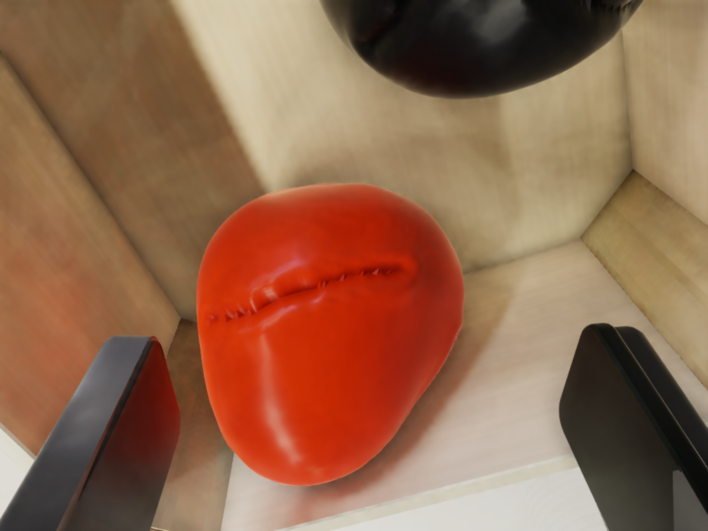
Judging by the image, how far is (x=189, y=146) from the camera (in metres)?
0.122

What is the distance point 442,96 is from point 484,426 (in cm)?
6.2

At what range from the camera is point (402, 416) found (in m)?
0.098

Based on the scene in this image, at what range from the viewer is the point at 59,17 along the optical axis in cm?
10.7

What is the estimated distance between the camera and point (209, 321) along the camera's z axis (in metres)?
0.091

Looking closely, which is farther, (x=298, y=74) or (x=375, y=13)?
(x=298, y=74)

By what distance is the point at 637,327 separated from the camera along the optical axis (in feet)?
0.360

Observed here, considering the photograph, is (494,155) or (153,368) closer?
(153,368)

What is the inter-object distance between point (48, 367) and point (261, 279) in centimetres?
4.4

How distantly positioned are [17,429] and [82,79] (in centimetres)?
7.2

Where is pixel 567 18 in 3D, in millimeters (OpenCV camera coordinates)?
(24, -28, 61)

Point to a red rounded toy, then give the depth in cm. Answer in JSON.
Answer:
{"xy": [308, 285], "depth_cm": 8.4}

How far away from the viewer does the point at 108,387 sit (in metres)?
0.063

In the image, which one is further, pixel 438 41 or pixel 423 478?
pixel 423 478

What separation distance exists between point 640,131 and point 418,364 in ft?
0.246

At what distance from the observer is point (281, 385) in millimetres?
84

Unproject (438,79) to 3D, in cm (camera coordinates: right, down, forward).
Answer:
(1.1, -2.5, 7.2)

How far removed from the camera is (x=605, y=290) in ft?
0.398
